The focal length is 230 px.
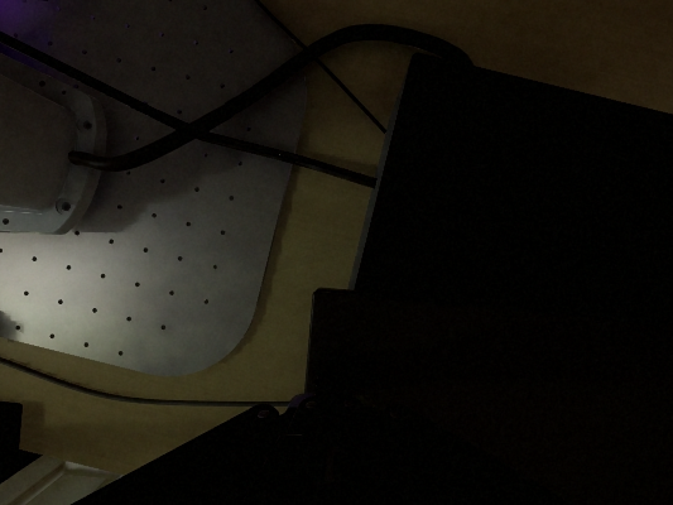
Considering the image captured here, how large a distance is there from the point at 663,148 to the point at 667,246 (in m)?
0.071

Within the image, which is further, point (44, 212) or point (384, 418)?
point (44, 212)

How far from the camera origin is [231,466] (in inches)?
3.36

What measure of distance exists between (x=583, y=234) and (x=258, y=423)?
23.4 cm

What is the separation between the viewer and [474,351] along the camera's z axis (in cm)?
14.5

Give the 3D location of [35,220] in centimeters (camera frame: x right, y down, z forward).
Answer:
(-28.6, -3.0, 23.0)

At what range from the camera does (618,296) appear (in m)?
0.164

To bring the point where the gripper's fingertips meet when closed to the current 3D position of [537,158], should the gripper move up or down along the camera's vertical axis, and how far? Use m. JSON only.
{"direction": "up", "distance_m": 0.144}

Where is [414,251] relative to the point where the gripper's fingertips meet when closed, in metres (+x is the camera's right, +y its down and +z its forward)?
(0.058, -0.077, 0.028)

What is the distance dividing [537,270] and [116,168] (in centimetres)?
35.3

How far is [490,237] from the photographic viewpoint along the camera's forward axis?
0.167 meters

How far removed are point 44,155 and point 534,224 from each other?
405 mm

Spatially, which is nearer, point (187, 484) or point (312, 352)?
point (187, 484)

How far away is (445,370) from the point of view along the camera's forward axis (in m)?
0.145

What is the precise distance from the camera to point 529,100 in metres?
0.166

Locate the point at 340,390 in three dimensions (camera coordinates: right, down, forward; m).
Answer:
(0.002, 0.065, 0.110)

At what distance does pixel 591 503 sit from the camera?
0.143 meters

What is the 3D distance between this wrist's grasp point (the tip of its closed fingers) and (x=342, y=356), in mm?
14

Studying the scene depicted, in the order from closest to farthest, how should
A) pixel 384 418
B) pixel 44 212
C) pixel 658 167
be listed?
pixel 384 418
pixel 658 167
pixel 44 212

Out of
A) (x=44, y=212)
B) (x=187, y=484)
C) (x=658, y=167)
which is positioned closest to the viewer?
(x=187, y=484)

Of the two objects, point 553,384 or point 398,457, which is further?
point 553,384

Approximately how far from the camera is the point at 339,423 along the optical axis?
8.5 centimetres

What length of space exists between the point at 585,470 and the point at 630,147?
220mm

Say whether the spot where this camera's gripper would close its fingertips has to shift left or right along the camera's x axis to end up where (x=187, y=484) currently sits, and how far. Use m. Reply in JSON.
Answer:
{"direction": "left", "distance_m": 0.041}

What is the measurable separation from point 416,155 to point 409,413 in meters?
0.156

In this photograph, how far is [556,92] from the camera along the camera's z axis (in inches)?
6.51

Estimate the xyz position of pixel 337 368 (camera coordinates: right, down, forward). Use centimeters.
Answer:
(0.1, 6.6, 13.3)
